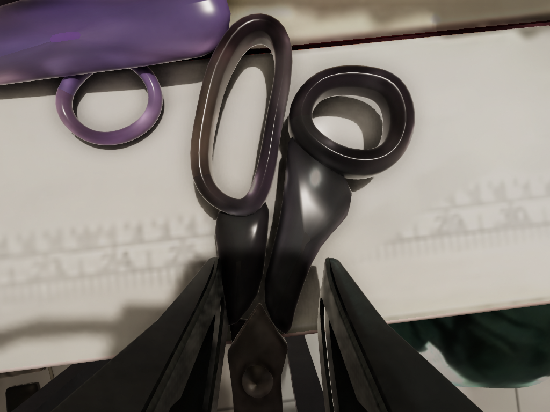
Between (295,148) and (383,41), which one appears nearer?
(295,148)

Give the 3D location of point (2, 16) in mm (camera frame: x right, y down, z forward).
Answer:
(-92, -64, 113)

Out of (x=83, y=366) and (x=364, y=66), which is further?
(x=83, y=366)

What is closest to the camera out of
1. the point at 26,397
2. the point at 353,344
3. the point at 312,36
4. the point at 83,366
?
the point at 353,344

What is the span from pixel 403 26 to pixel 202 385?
0.479 ft

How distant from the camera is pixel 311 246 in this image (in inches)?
4.27

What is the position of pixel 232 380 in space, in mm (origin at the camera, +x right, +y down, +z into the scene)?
(-14, 56, 109)

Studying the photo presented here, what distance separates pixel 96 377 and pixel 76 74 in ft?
0.343

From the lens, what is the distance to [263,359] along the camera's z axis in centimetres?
10.9

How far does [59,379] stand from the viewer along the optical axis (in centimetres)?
65.1

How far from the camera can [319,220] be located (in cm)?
10.9

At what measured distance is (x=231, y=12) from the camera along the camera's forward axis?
13.2 centimetres

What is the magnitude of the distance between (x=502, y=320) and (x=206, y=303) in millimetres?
821

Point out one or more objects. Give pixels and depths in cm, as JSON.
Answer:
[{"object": "black handled scissors", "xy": [241, 220], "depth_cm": 11.1}]

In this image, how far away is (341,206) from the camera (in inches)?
4.35

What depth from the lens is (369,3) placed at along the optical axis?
0.438 ft

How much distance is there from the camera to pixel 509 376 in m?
0.746

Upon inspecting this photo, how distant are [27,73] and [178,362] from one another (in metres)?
0.114
